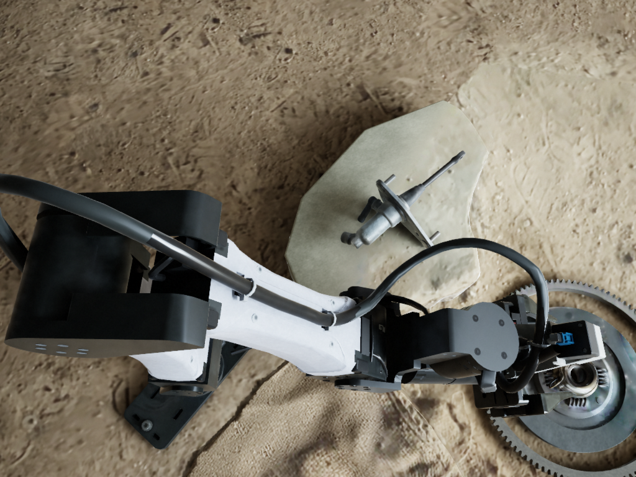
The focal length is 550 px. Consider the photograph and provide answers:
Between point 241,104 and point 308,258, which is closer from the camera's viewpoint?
point 308,258

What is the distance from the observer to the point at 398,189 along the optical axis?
73.8 cm

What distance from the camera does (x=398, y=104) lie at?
0.841 m

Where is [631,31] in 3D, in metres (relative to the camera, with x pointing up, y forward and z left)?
(0.336, 0.890, -0.511)

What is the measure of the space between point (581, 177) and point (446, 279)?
291 mm

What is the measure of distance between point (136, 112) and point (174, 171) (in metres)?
0.132

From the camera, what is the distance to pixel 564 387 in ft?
2.194

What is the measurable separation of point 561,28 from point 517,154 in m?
0.259

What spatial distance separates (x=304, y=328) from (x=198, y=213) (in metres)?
0.124

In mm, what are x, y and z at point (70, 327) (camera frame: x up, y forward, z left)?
(-49, 303, 137)

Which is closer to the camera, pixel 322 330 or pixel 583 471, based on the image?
pixel 322 330

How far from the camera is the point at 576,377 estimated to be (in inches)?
27.17

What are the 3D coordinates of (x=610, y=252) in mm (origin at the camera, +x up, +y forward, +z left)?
(-20, 765, -408)

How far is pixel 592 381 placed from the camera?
658 mm

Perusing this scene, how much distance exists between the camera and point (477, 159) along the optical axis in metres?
0.749

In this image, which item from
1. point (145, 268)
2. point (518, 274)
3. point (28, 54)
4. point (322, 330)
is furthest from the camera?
point (28, 54)

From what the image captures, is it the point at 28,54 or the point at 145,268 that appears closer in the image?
the point at 145,268

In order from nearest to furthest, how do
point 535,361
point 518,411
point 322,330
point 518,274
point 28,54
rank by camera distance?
point 322,330 → point 535,361 → point 518,411 → point 518,274 → point 28,54

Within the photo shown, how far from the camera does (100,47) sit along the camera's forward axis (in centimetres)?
92.6

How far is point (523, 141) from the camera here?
2.675 feet

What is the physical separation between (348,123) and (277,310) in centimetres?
51.2

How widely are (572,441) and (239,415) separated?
402mm

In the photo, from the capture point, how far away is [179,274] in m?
0.340
